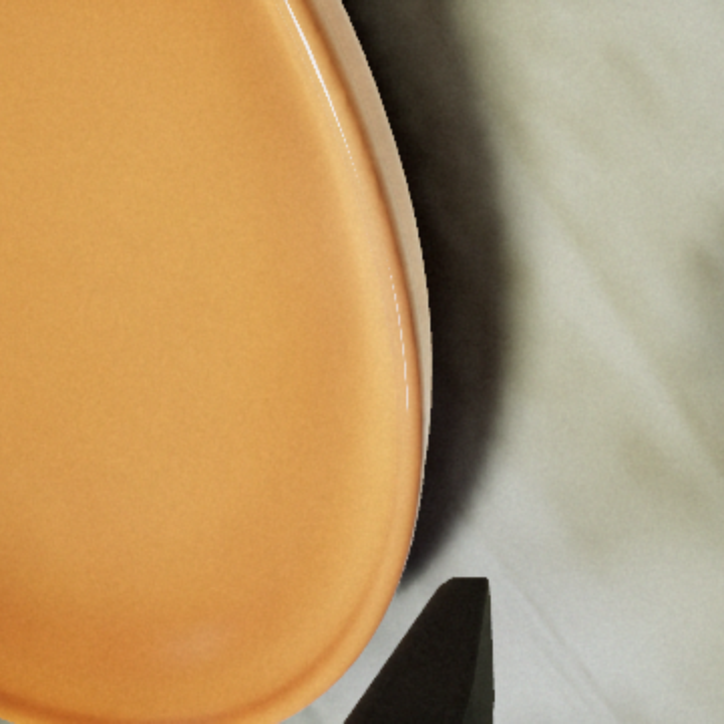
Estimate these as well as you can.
(1) How far off are the gripper fingertips from the spot at pixel column 503, row 177? Answer in a sentence.
Solution: The gap between the jaw tips and the spot at pixel column 503, row 177 is about 4.8 centimeters.
(2) Say whether the arm needs to shift left or right to align with the spot at pixel column 256, row 45. Answer in a sentence.
Solution: To grasp the spot at pixel column 256, row 45, the jaws have to slide left.
(3) how far forward along the gripper's axis is the spot at pixel column 256, row 45 relative to the finger tips
Answer in a sentence.
Solution: The approach depth from the fingertips to the spot at pixel column 256, row 45 is about 4.9 centimeters.
